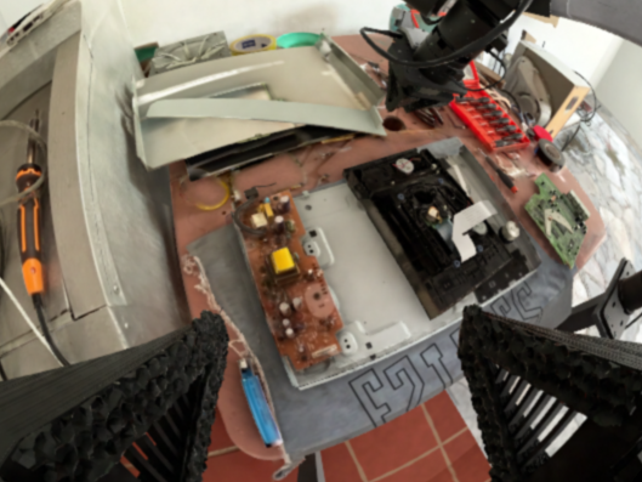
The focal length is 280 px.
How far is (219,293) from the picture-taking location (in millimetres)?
300

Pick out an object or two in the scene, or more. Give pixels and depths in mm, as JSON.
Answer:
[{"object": "black disc drive mechanism", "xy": [431, 266], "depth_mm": 299}, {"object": "green circuit board", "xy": [539, 204], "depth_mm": 360}, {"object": "metal cover", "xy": [158, 142], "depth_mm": 322}, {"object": "blue cylinder", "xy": [265, 426], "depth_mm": 221}, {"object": "grey metal panel", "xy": [168, 111], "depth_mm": 342}]

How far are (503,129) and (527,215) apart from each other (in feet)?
0.646

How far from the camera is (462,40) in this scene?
0.205 metres

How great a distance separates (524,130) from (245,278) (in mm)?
623

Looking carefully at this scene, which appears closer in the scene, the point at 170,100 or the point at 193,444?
the point at 193,444

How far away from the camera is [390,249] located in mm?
325

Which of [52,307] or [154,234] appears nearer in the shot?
[52,307]

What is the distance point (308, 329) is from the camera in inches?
10.55

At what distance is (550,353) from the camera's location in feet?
0.150

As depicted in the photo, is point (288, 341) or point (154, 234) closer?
point (288, 341)

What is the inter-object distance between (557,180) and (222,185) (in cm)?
62.3

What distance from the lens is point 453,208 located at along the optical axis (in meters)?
0.336

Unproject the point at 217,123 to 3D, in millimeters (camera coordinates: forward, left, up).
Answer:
(356, 147, 167)

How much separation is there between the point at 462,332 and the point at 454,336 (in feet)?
0.786

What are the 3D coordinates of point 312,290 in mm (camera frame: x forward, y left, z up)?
(286, 9, -51)

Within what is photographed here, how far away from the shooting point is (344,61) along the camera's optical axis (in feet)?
1.451

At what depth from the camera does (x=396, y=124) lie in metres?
0.460
